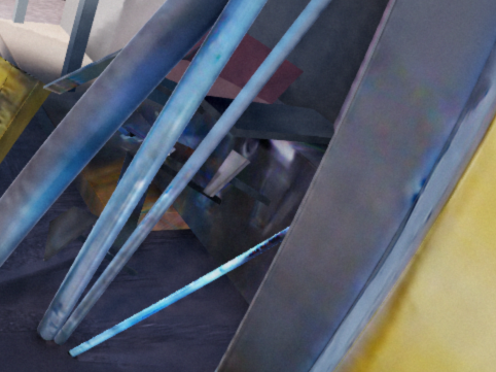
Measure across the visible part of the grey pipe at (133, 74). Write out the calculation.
Real size ≈ 4.8 cm
Opposite edges: (114, 58), (152, 91)
Apparent size = √((152 − 114)² + (91 − 58)²) = 50 px
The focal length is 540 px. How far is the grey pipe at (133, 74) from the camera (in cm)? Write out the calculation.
Depth = focal length × real size ÷ apparent size = 540 × 4.8 ÷ 50 = 51.8 cm
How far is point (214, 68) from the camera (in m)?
0.474
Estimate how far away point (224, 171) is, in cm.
72.9
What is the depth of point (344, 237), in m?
0.441
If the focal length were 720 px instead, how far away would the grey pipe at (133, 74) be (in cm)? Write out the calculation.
Depth = focal length × real size ÷ apparent size = 720 × 4.8 ÷ 50 = 69.1 cm
